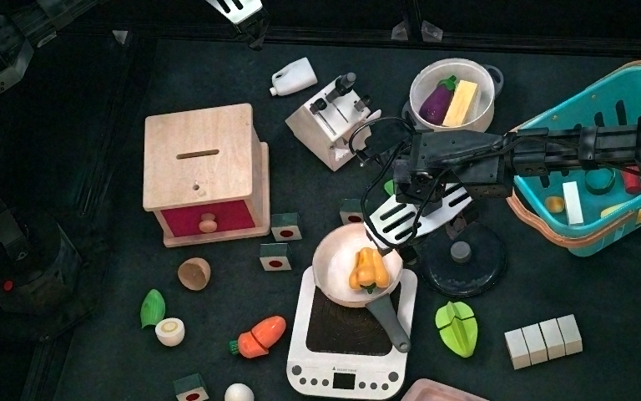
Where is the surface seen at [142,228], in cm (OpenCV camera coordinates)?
(-24.9, 3.9, 224.5)

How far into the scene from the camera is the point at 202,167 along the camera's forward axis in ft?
7.045

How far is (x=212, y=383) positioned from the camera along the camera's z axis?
2.099m

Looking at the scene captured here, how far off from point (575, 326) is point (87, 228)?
0.688 m

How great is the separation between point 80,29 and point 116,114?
0.585ft

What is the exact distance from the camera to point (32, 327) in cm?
216.0

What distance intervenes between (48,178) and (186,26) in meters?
0.308

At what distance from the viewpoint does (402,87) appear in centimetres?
228.9

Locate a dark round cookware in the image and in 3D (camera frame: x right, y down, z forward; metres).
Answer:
[463,273], at (0.187, 0.095, 2.099)

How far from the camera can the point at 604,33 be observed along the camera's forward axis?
2.256 metres

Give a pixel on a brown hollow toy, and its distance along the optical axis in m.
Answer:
[196, 277], 2.185 m

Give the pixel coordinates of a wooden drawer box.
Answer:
[206, 166]

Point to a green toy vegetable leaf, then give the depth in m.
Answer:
[153,308], 2.160 m

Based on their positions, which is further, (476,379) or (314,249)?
(314,249)

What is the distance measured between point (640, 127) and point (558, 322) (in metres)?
0.428

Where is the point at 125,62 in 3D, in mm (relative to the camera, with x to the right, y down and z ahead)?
(-290, -205, 2389)

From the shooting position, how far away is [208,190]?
6.978 ft

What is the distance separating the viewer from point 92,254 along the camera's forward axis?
2.202 m

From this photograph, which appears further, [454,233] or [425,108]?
[425,108]

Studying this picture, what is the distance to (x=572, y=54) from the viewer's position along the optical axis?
2261 mm

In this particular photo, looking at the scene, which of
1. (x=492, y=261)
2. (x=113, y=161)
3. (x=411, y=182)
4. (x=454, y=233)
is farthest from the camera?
(x=113, y=161)
